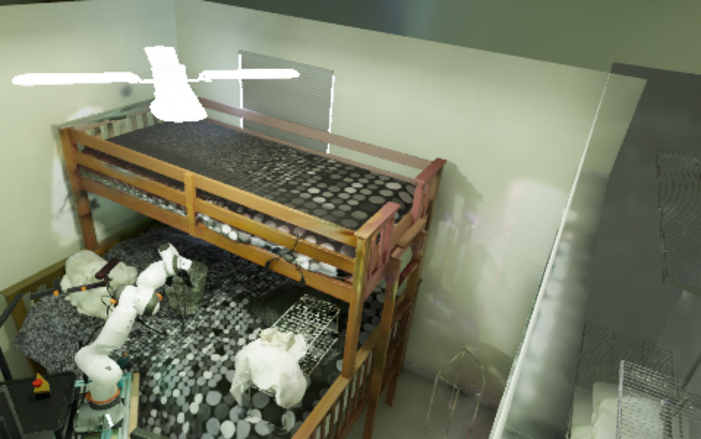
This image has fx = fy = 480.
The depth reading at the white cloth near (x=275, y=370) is 226 centimeters.
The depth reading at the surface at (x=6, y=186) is 282 centimeters.
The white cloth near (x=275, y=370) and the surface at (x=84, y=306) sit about 147 centimeters from each other.
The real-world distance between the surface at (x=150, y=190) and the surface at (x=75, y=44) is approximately 107 centimeters.
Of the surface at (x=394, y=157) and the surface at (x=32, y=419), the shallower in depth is the surface at (x=32, y=419).
